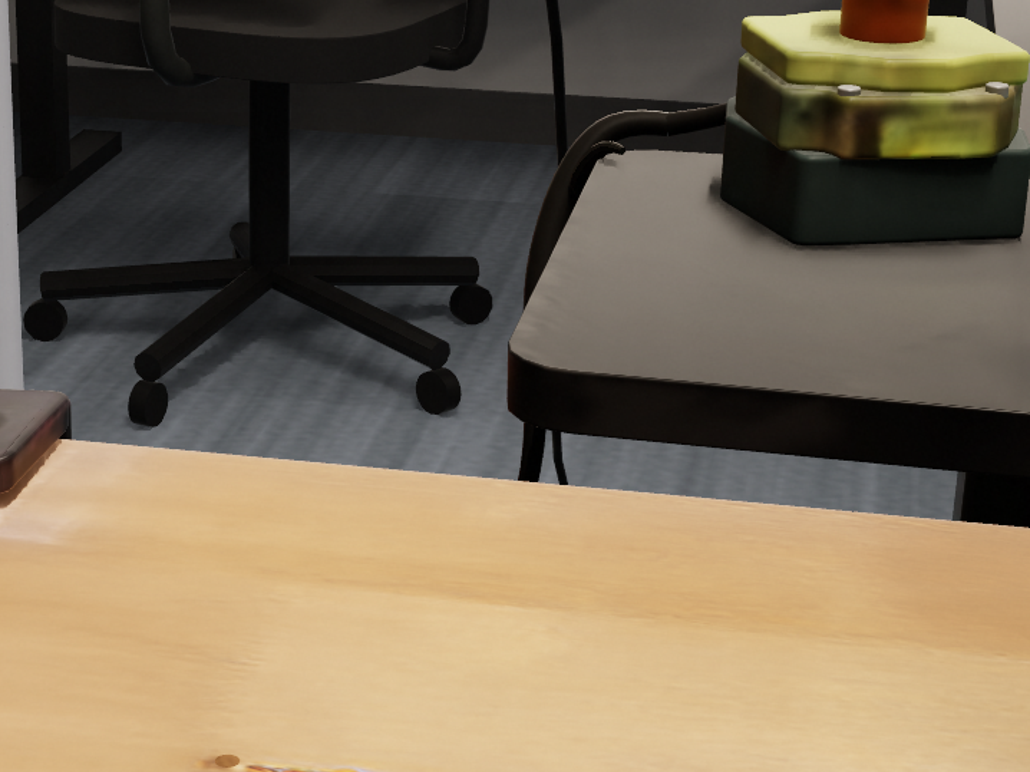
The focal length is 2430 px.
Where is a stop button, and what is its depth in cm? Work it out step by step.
Pixel: (802, 121)
Edge pixels: (736, 93), (1021, 93)
Size in the image = 1021 - 736 = 285 px
True size ≈ 9.1 cm
Depth = focal length · true size / size in the image = 2430 · 9.1 / 285 = 77.6 cm
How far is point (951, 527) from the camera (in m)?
0.521
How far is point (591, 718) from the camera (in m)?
0.439
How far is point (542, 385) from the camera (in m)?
0.666
